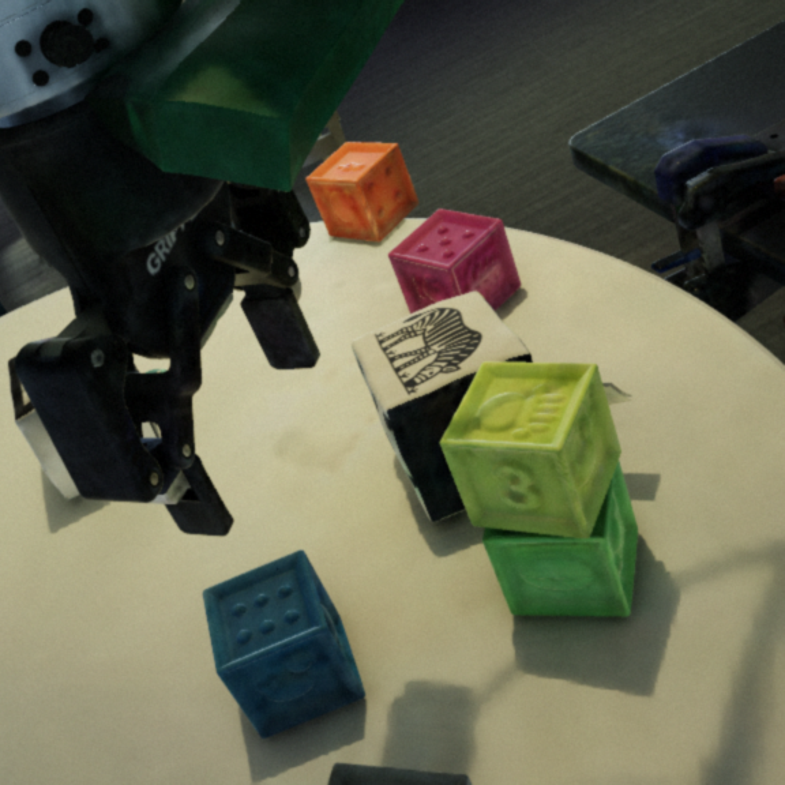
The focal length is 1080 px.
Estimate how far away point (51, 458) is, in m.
0.702
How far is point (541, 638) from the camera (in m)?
0.502
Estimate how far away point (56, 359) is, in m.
0.326
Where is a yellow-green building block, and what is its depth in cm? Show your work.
Pixel: (504, 446)
Endpoints: (521, 531), (540, 362)
Size in the image = √((540 − 521)² + (531 − 362)²) = 170 px
True size ≈ 7.5 cm
Distance from the camera = focal length × true size ÷ size in the image = 1080 × 7.5 ÷ 170 = 47.6 cm
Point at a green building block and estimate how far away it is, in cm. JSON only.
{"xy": [582, 585], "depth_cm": 49.1}
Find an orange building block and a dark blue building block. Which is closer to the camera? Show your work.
Orange building block: at (364, 180), depth ≈ 81.4 cm
Dark blue building block: at (275, 605), depth ≈ 51.2 cm
Comparison: 51.2 < 81.4
Closer: dark blue building block
